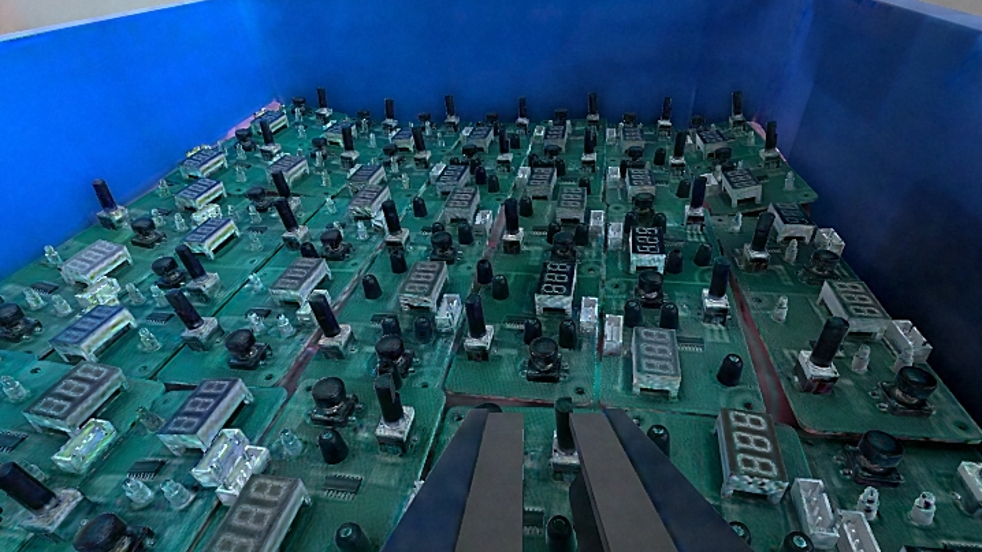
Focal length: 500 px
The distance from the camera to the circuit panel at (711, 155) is 31.8 cm.
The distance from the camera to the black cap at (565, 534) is 11.6 cm.
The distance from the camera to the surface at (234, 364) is 18.3 cm.
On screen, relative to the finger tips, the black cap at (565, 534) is lower.
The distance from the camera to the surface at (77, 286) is 22.9 cm.
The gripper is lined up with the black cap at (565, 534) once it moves 0.5 cm to the right and 2.1 cm down.
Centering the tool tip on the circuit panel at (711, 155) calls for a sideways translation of 11.4 cm to the right.
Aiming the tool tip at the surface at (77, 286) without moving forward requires 20.9 cm to the left and 3.2 cm up.
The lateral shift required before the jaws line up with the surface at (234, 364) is 11.1 cm to the left.
